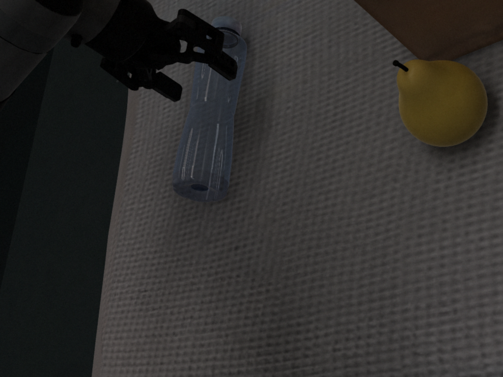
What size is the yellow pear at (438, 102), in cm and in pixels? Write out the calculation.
Physical size ~ 7.4 cm
Edge pixels: (398, 103), (487, 101)
Size in pixels = sqrt((487 - 398)**2 + (103 - 101)**2) = 89 px
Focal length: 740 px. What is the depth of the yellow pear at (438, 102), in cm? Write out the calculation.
Distance from the camera = focal length * physical size / size in pixels = 740 * 7.4 / 89 = 61.5 cm
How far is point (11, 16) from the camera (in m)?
0.59
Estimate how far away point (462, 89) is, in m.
0.61
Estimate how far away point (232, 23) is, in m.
0.90
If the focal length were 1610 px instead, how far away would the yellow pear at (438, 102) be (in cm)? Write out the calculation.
Distance from the camera = focal length * physical size / size in pixels = 1610 * 7.4 / 89 = 133.9 cm
